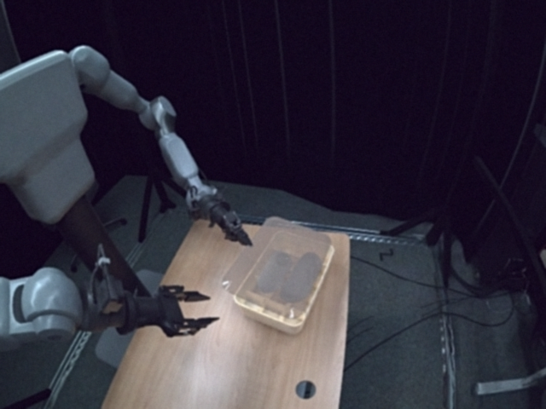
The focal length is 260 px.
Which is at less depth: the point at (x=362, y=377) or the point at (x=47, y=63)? The point at (x=47, y=63) is nearer.
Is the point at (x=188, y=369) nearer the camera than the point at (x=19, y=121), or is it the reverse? Should be the point at (x=19, y=121).
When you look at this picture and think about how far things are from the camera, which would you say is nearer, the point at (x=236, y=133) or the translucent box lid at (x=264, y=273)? The translucent box lid at (x=264, y=273) is closer.
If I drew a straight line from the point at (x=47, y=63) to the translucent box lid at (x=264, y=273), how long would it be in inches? Around 28.2 inches.
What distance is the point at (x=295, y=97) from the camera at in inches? Approximately 62.2 inches.
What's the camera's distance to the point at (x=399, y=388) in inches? The camera is 37.1 inches from the point at (x=399, y=388).
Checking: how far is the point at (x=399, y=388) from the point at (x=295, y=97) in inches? 69.0 inches
